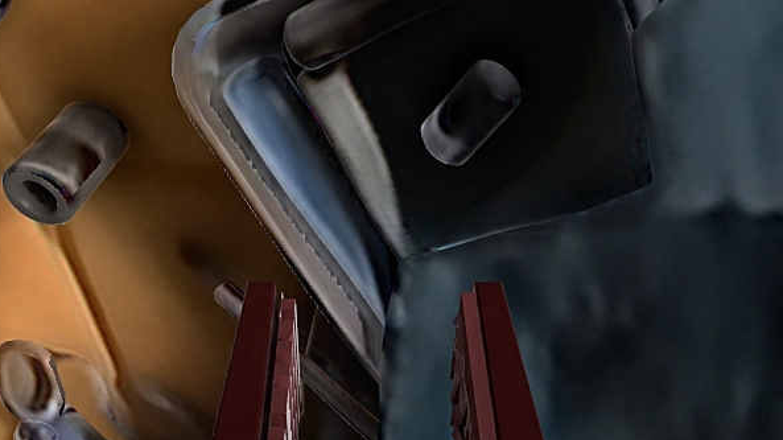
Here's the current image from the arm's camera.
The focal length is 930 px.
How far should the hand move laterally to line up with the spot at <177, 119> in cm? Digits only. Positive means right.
-5.6
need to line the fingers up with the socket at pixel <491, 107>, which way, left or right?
right
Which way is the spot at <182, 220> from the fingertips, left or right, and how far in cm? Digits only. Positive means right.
-5.9
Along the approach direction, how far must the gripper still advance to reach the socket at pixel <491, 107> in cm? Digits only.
6.4
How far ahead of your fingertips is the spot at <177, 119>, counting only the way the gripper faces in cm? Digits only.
13.3
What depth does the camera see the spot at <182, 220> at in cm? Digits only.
29.6
